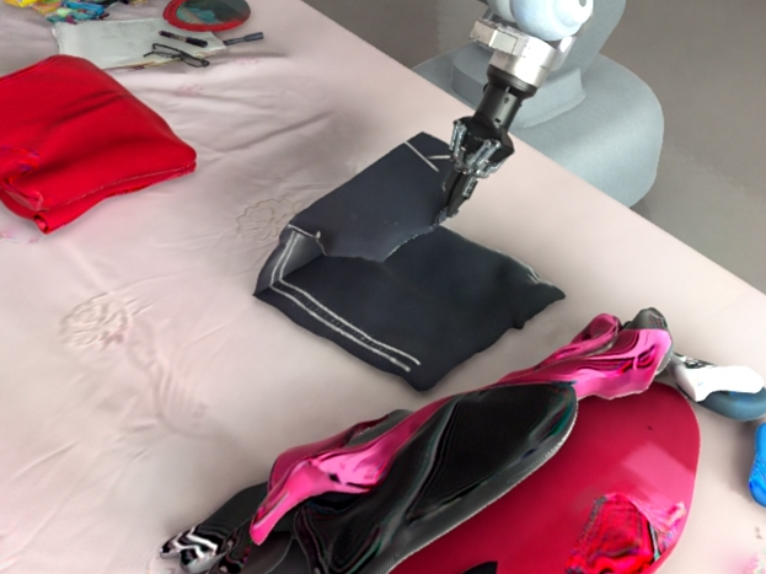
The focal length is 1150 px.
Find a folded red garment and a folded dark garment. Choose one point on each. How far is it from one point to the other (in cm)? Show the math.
Folded red garment: at (74, 153), depth ≈ 175.5 cm
Folded dark garment: at (427, 284), depth ≈ 160.8 cm
Difference in the image plane ≈ 57.8 cm
Depth difference = 175.5 − 160.8 = 14.7 cm
Straight-line distance = √(difference in the image plane² + depth difference²) = √(57.8² + 14.7²) = 59.6 cm
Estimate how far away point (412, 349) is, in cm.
149.9
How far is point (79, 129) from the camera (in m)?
1.806
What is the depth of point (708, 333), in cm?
152.0
